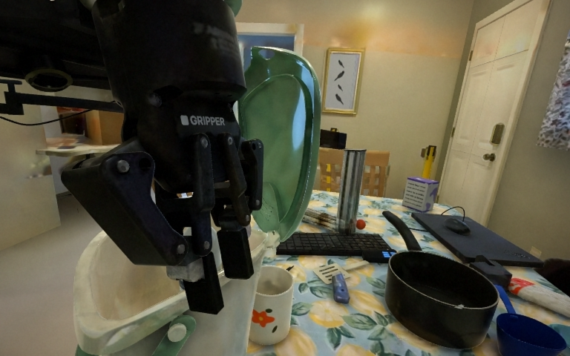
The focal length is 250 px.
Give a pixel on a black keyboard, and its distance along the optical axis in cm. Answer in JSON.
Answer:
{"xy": [366, 242], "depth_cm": 75.8}

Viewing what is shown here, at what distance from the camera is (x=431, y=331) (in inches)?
17.32

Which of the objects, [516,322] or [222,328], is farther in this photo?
[516,322]

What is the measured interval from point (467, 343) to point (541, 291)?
0.309 meters

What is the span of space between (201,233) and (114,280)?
11.65 inches

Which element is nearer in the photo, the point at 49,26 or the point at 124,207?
the point at 124,207

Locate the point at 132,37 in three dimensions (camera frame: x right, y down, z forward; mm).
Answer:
(-70, -64, 116)

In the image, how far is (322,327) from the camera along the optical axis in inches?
18.31

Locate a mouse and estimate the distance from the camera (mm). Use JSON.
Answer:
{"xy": [453, 227], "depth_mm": 865}

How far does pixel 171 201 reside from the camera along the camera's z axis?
143mm

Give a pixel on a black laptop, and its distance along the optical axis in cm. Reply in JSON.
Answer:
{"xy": [435, 223], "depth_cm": 93.0}

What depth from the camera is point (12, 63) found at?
0.143m

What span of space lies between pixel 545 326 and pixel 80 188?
2.174 ft

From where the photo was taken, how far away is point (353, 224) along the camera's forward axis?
808 mm

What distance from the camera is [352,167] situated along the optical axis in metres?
0.762

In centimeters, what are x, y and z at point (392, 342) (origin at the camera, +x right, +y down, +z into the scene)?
(18.8, 28.8, 44.4)

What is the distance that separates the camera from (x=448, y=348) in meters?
0.438

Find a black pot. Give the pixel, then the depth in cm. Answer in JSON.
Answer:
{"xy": [417, 281], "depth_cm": 60.0}

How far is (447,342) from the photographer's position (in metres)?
0.433

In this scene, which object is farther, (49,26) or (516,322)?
(516,322)

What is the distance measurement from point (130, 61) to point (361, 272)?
2.143ft
